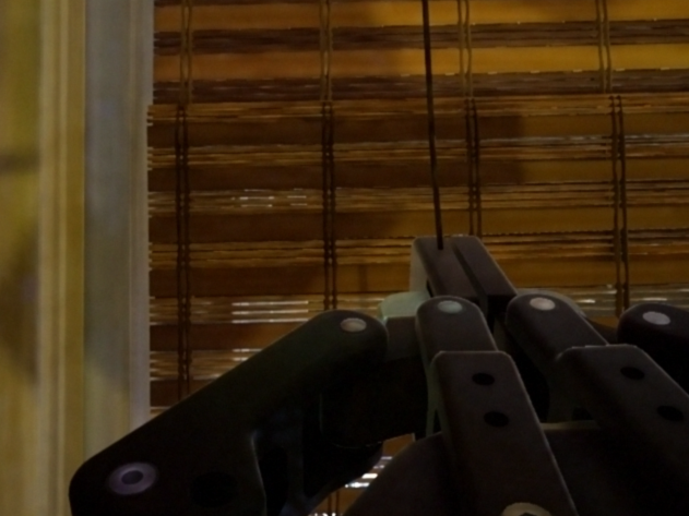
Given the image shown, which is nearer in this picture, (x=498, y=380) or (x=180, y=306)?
(x=498, y=380)

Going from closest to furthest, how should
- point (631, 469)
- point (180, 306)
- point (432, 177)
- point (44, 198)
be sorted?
1. point (631, 469)
2. point (432, 177)
3. point (44, 198)
4. point (180, 306)

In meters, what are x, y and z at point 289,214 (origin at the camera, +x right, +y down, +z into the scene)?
(-0.019, -0.015, 0.244)

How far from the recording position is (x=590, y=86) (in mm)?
262

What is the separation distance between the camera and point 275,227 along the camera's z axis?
24.3 cm

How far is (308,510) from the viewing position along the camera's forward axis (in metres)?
0.11

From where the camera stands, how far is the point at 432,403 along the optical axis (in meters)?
0.10

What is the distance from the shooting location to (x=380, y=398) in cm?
12.0

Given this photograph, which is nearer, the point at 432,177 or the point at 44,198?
the point at 432,177

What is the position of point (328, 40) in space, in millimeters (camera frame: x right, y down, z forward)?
(-6, -79, 254)

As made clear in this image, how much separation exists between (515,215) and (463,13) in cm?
7.7

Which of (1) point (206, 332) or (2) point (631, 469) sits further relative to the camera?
(1) point (206, 332)

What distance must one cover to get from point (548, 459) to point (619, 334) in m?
0.05

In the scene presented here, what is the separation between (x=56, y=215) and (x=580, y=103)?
0.18 m

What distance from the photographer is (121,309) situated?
237 millimetres

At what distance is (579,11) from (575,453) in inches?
8.26

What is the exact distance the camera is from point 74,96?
0.23 metres

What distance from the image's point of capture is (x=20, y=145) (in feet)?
0.67

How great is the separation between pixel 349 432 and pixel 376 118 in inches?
5.81

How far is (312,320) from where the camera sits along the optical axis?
0.12m

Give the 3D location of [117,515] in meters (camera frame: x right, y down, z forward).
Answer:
(-0.025, 0.029, 0.078)

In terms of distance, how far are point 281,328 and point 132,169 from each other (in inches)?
3.00

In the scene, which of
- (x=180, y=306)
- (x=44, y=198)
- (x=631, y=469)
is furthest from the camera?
(x=180, y=306)
